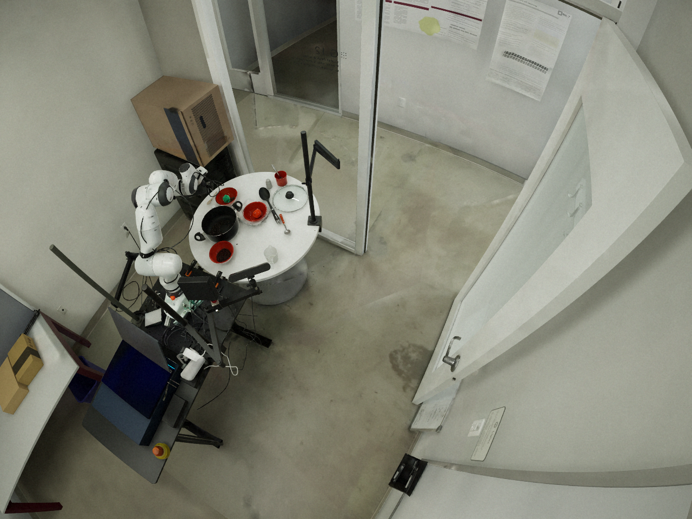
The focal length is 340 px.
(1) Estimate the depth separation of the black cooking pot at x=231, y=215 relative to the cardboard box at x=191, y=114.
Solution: approx. 0.34m
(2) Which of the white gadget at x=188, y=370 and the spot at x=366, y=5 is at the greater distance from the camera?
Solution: the white gadget at x=188, y=370
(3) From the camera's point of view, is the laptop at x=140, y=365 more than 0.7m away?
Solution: yes
